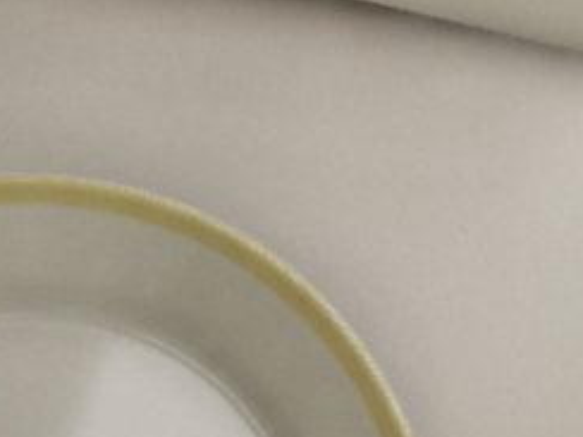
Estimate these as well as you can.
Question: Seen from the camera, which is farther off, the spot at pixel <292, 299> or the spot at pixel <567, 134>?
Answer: The spot at pixel <567, 134>

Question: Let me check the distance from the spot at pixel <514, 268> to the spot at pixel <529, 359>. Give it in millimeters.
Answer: Approx. 26 mm

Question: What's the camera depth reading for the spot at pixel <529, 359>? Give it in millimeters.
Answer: Approx. 295 mm

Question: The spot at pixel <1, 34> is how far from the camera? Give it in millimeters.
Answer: Approx. 314 mm

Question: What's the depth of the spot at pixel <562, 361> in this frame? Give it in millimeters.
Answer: Approx. 295 mm

